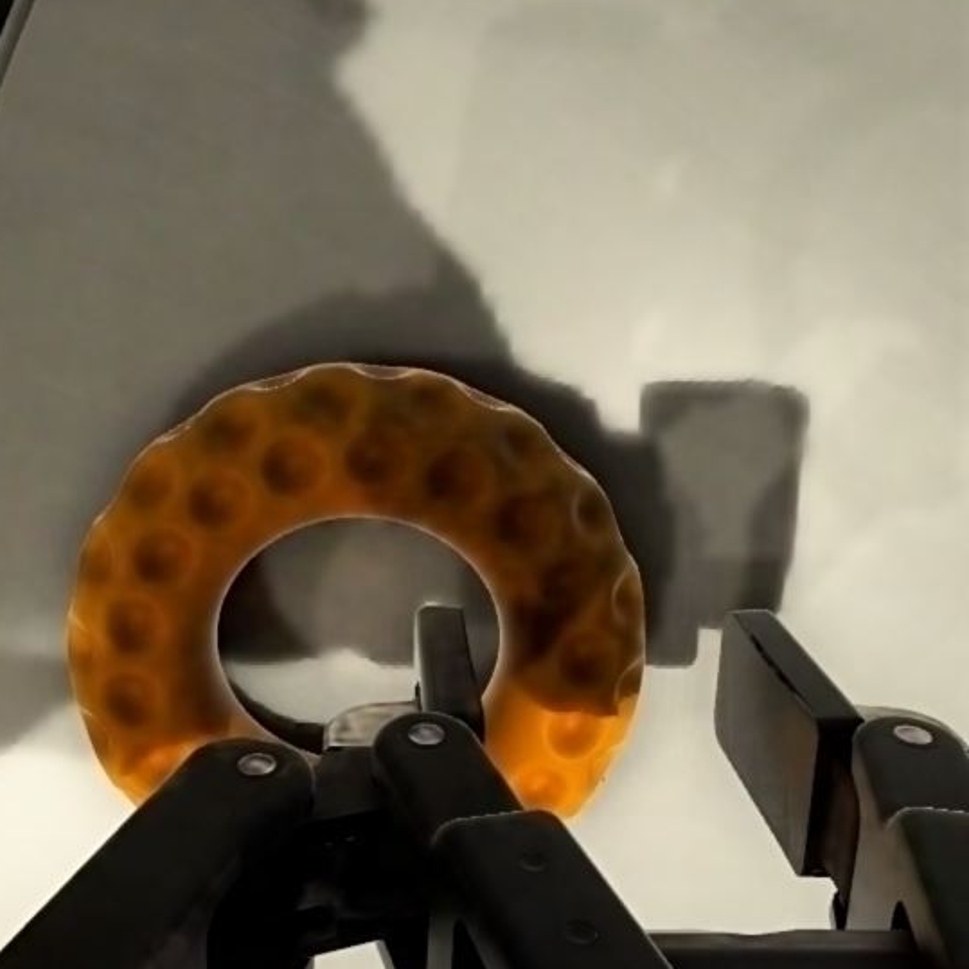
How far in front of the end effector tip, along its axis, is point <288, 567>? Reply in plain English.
0.014 metres.

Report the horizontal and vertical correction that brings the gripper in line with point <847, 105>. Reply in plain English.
Shift it 0.037 metres to the right and 0.082 metres up.

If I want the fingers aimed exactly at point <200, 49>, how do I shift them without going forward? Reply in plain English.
It needs 0.057 metres to the left and 0.089 metres up.

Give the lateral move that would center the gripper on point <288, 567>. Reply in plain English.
That's 0.047 metres to the left.

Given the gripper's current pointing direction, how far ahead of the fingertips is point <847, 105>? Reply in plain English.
0.015 metres ahead.

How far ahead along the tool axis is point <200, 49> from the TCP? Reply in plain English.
I'd say 0.015 metres.

